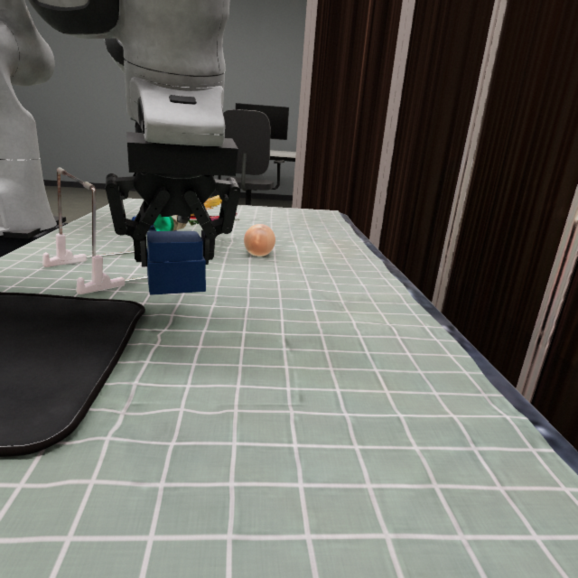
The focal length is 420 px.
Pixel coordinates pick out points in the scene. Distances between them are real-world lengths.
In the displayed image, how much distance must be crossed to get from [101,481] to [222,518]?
0.087m

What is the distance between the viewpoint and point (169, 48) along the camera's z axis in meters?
0.340

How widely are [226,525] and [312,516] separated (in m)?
0.055

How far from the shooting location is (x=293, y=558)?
0.804ft

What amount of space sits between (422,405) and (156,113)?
13.46 inches

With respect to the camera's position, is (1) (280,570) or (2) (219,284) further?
(2) (219,284)

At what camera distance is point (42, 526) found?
0.253 m

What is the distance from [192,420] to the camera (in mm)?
355

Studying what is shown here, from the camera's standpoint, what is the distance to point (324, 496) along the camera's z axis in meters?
0.290

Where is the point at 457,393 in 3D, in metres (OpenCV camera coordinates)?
(0.167, 0.104, 0.422)

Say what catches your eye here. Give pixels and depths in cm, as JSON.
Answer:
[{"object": "ball", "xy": [260, 238], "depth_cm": 79.9}, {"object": "wire stand", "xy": [102, 281], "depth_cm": 60.2}, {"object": "blue block", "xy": [164, 248], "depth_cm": 46.9}]

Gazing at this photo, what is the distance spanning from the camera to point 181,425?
348 millimetres

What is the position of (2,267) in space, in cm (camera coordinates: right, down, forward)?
(-45.0, -3.3, 66.6)

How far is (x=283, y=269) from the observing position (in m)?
0.759

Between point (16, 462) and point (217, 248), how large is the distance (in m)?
0.596

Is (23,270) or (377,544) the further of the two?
(23,270)

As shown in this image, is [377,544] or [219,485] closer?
[377,544]

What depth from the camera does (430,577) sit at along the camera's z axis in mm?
241
